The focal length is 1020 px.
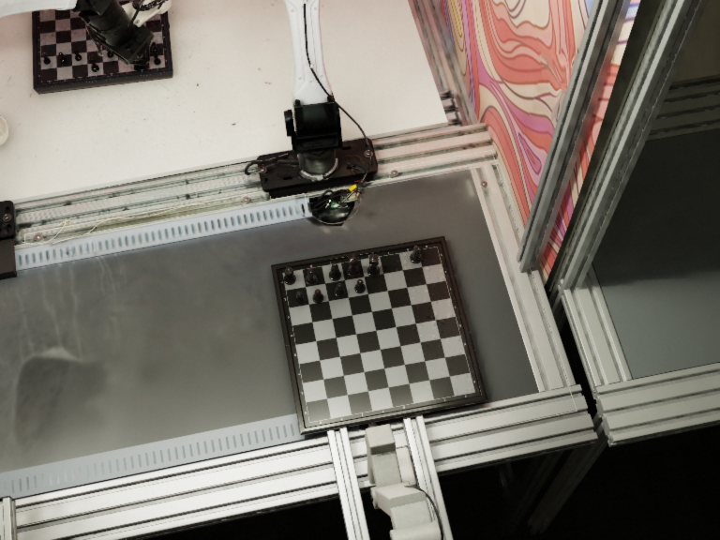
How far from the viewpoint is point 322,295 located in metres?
1.620

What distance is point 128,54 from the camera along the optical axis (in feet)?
5.609

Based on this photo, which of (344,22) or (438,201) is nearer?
(438,201)

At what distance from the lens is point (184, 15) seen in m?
1.909

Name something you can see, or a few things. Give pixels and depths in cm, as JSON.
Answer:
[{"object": "chess board", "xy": [408, 360], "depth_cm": 157.9}]

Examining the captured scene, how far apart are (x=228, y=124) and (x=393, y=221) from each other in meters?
0.347

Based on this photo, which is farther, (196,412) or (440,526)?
(196,412)

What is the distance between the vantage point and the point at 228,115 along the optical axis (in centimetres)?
180.6

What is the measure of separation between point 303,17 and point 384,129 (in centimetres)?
32.0

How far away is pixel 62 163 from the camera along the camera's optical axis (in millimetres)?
1758

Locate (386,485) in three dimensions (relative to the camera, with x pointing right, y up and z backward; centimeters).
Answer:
(3.4, -27.7, -131.7)

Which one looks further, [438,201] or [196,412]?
[438,201]

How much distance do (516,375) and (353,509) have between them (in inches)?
13.07

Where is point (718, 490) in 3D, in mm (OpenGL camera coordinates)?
(798, -491, -2274)

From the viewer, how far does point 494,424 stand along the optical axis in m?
1.553

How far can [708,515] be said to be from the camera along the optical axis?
2.249 m

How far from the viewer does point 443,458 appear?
1.535 meters

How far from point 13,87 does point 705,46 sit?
1.261m
